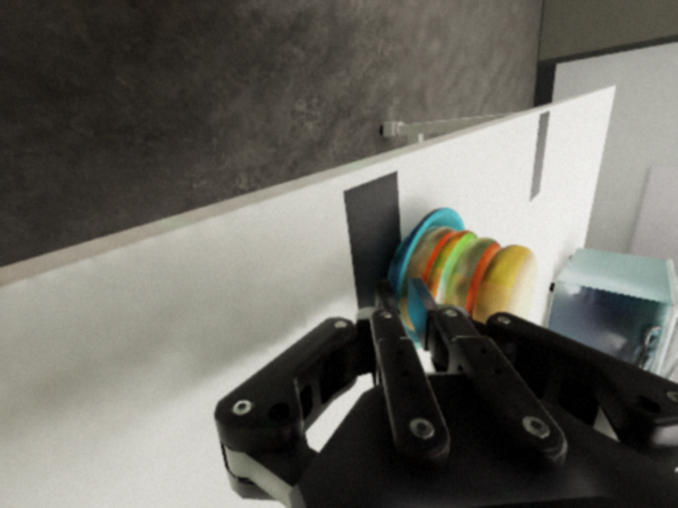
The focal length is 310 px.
(1) Point (517, 143) is how far from the camera (inches)? A rough figure will do.
Solution: 13 in
(2) Point (11, 434) is how far from the camera (inches)? A rough figure will do.
Solution: 3 in
(3) Point (248, 334) is how far from the camera (inches)? A rough figure will do.
Solution: 5 in
